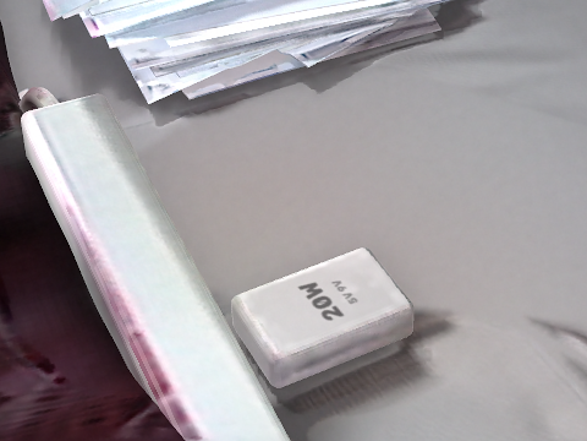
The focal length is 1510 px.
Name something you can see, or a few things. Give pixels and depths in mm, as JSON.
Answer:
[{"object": "white power strip", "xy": [108, 179], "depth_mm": 581}, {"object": "white charger plug", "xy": [352, 310], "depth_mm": 545}]

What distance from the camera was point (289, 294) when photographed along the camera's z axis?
552 mm

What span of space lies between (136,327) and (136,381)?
0.062 ft

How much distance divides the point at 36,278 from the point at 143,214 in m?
0.048

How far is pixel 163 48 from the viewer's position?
66.3 centimetres

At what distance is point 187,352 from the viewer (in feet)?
1.708

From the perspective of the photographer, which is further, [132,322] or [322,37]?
[322,37]

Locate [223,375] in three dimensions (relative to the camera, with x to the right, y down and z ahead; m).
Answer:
(-0.024, 0.053, 0.514)

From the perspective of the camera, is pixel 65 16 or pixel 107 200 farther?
pixel 65 16

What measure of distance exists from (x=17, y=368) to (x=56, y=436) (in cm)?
5.1

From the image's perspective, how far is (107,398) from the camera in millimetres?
514

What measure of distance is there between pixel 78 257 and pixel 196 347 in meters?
0.072

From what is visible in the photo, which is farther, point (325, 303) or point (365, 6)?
point (365, 6)

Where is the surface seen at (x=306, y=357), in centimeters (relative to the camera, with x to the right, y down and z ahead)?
(0.5, 4.8, 53.6)

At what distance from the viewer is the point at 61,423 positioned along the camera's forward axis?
0.501 metres

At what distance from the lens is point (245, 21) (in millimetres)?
664

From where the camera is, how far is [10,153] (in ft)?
2.045

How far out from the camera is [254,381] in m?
0.513
